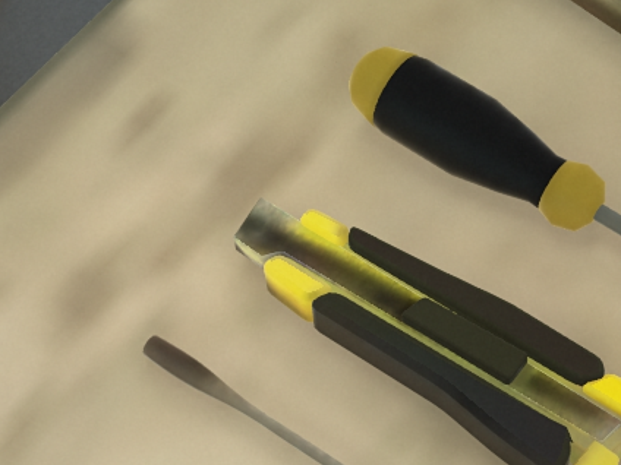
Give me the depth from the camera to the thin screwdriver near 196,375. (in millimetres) Its depth is about 492 mm.
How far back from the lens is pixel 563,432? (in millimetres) 464 mm or so.
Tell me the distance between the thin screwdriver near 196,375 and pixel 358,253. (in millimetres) Looks like 61 mm.
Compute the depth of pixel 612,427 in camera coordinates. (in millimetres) Its depth is about 467 mm.
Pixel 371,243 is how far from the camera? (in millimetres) Roughly 503 mm from the viewpoint.
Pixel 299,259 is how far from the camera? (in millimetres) Depth: 505 mm.
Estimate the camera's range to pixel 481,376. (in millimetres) Roughly 480 mm.
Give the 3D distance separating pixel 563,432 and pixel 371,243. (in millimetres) Somewhere around 84 mm.
